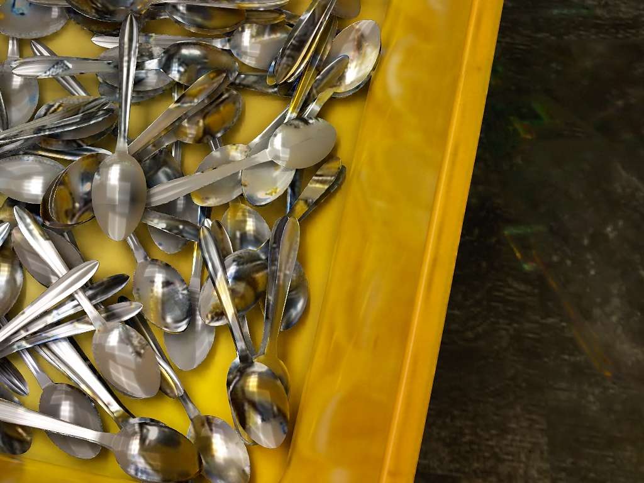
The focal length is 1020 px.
Input: Between the loose spoon near (249, 288) and the surface at (251, 112), what's the distance?
Output: Best guess: 15.8 cm.
Input: distance from camera to the surface at (363, 239)?
Output: Its depth is about 74.5 cm.
Input: Estimate how far from the lens the surface at (264, 393) is.
Output: The surface at (264, 393) sits about 74.5 cm away.
Input: Estimate how far from the lens the loose spoon near (249, 288) is.
Output: Maybe 77.7 cm.
Input: I want to know how far the surface at (266, 309) is from the camera.
Output: Close to 78.0 cm.
Input: If I drew a straight line from the surface at (123, 136) to the surface at (363, 239), how long would it be?
Output: I get 19.9 cm.
